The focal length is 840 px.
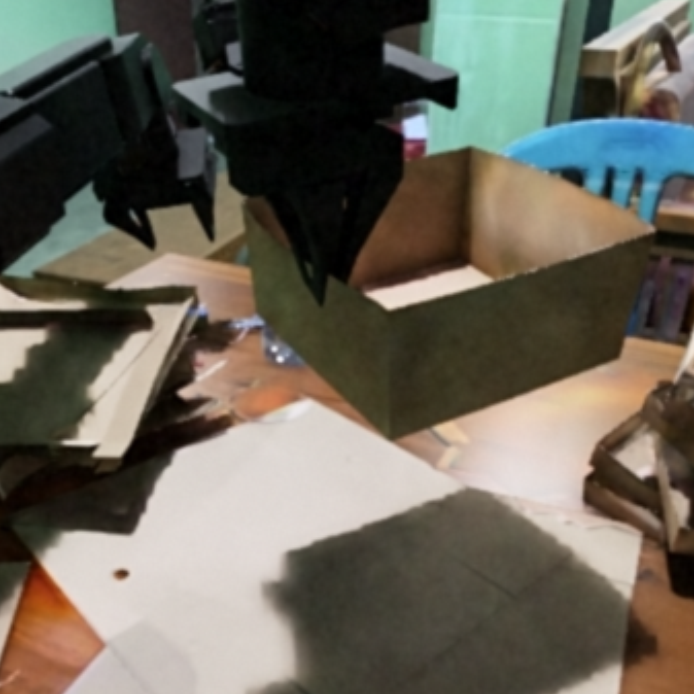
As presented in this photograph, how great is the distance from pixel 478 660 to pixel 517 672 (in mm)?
23

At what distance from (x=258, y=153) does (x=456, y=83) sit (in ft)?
0.290

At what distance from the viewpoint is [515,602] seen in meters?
0.510

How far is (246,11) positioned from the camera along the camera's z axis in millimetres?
329

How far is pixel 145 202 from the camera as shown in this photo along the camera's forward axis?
30.29 inches

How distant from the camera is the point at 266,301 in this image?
47.9cm

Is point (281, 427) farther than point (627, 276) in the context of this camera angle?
Yes

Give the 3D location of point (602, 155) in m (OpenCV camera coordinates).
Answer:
(0.400, -0.291, 1.409)

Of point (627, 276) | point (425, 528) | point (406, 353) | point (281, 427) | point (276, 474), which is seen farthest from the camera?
point (281, 427)

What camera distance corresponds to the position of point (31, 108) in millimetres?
527

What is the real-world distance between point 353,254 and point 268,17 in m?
0.103

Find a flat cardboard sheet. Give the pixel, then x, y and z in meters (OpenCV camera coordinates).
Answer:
[274,530], at (-0.051, 0.130, 0.574)

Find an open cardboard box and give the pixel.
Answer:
[458,250]

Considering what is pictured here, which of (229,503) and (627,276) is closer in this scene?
(627,276)

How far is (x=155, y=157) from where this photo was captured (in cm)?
74.4

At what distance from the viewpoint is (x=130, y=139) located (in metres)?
0.660

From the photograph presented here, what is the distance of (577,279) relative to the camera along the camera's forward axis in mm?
402

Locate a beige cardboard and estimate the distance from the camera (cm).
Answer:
[182, 295], 70.1 cm

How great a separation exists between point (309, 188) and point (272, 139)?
26 millimetres

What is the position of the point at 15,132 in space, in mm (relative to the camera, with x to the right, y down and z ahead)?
(-197, -123, 507)
